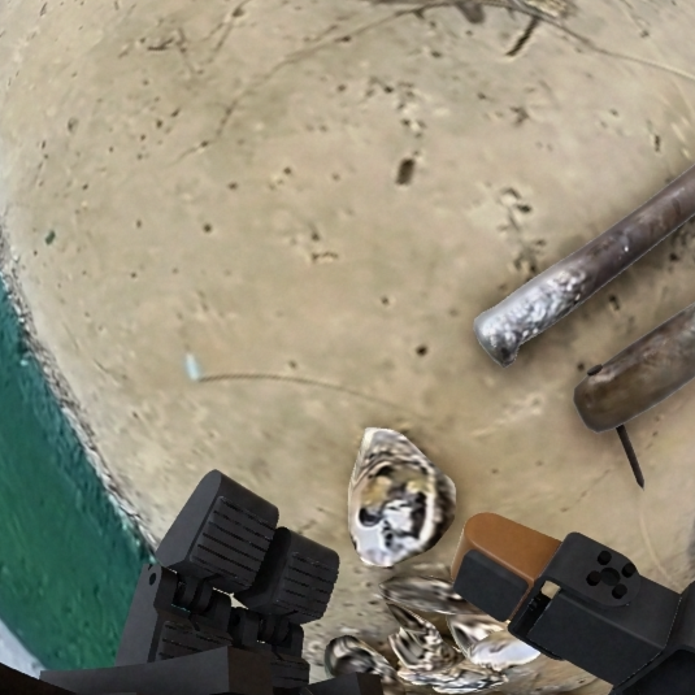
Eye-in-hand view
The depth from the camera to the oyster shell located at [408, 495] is 16 cm.
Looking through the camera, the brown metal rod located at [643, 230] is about 11 cm away.
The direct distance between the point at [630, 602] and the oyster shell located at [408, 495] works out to 10 cm.
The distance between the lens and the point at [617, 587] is 7 cm.
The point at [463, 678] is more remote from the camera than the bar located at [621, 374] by 7 cm.
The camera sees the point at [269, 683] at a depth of 3 cm.
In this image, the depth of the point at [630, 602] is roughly 7 cm.
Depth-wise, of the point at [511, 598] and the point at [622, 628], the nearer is the point at [622, 628].
